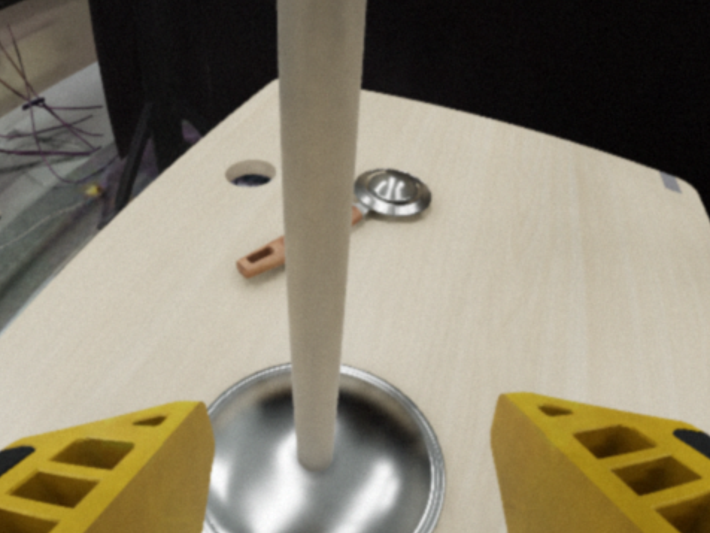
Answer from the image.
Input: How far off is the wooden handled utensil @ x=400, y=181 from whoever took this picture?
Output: approximately 428 mm
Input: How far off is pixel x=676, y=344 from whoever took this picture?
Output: approximately 342 mm
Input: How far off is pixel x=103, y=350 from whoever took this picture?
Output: approximately 298 mm
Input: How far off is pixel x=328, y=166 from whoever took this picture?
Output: approximately 111 mm
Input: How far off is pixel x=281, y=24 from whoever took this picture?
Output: approximately 91 mm
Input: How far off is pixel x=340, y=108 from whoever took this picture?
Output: approximately 102 mm
